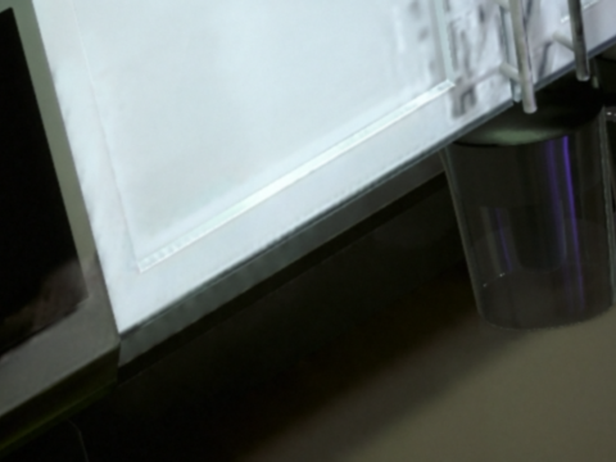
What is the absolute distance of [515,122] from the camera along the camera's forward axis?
9.767 ft

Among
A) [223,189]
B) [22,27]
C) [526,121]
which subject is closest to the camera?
[22,27]

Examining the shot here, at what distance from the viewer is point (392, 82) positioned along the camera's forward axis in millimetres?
2604

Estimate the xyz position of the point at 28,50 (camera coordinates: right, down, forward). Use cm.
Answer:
(-20.1, -13.0, 224.9)

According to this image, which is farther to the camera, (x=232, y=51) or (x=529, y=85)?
(x=529, y=85)

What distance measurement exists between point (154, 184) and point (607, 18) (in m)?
0.470

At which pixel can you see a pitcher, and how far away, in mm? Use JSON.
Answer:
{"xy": [519, 240], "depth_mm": 3047}

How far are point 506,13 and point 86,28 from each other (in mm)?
429

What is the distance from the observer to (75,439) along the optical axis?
2913 millimetres

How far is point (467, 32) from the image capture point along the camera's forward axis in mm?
2620

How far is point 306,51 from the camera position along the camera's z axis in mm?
2526

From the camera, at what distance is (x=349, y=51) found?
2.557 m

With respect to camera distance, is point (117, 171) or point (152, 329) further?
point (152, 329)

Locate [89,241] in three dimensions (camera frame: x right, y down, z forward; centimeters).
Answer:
(-16.6, 0.8, 237.1)

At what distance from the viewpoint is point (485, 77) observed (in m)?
2.659

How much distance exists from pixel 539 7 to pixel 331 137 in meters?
0.222

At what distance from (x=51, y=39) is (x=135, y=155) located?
0.156 meters

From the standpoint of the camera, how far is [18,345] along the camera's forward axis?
2.376m
